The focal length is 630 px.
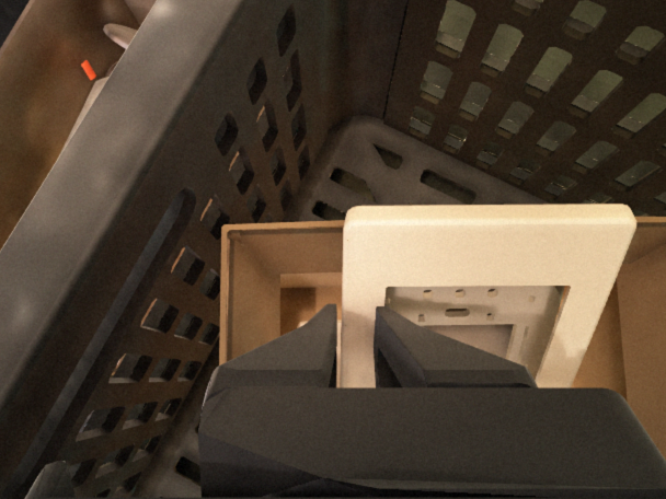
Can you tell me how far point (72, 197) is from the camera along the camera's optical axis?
137mm

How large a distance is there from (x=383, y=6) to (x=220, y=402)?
0.180 metres

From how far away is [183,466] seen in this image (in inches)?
12.74

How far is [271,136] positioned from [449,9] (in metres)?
0.200

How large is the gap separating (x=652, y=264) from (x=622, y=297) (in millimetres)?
23

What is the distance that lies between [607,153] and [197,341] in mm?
254

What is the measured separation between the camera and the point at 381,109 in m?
0.318

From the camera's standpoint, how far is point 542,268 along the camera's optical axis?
166 millimetres

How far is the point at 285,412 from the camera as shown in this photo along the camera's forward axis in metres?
0.100

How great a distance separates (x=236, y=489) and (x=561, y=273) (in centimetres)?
10.7

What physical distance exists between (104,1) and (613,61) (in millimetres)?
505

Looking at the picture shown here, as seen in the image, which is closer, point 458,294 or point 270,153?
point 458,294

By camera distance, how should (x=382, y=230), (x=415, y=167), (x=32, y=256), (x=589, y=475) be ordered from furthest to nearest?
1. (x=415, y=167)
2. (x=382, y=230)
3. (x=32, y=256)
4. (x=589, y=475)

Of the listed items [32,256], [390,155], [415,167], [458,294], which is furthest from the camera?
[390,155]

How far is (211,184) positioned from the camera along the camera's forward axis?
19.0 centimetres

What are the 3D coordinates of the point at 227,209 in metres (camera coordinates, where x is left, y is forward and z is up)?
(0.037, 0.218, 0.014)

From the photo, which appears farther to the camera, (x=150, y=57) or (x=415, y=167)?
(x=415, y=167)

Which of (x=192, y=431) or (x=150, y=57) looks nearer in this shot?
(x=150, y=57)

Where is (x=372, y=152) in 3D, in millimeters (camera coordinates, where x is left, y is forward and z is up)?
(-21, 325, 50)

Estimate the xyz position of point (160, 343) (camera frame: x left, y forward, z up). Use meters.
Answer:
(0.060, 0.216, -0.032)

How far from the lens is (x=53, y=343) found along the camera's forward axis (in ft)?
0.451

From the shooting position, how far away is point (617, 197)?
282 millimetres

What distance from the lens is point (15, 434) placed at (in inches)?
5.56
